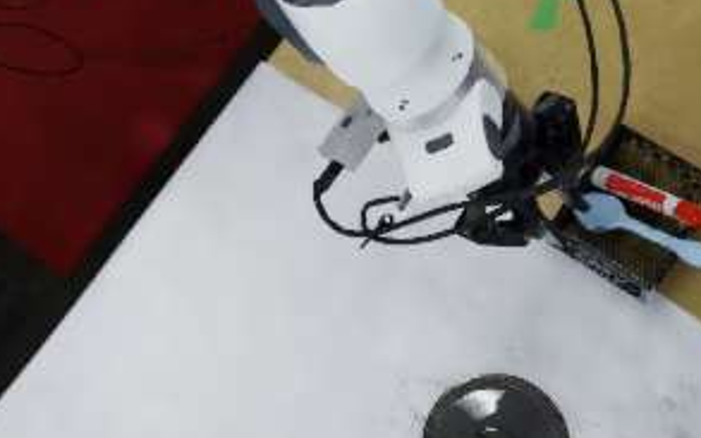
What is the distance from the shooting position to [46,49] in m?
2.088

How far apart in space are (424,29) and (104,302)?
0.495m

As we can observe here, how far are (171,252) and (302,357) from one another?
0.159m

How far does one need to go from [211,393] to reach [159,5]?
3.467ft

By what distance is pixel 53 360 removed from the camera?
3.918 feet

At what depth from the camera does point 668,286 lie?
1136mm

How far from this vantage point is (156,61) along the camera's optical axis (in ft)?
6.744

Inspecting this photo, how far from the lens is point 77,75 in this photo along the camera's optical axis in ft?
6.787

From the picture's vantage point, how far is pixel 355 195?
119.3cm

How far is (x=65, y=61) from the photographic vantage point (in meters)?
2.078

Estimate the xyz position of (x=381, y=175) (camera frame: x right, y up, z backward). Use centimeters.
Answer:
(2.8, 3.9, -119.2)

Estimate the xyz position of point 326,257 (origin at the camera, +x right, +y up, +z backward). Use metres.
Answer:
(-0.022, -0.034, -1.182)

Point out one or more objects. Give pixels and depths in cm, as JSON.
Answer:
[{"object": "red marker", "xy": [656, 199], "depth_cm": 109.3}, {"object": "light blue spoon", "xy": [601, 214], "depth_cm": 114.0}]

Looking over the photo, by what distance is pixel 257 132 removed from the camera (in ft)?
4.006
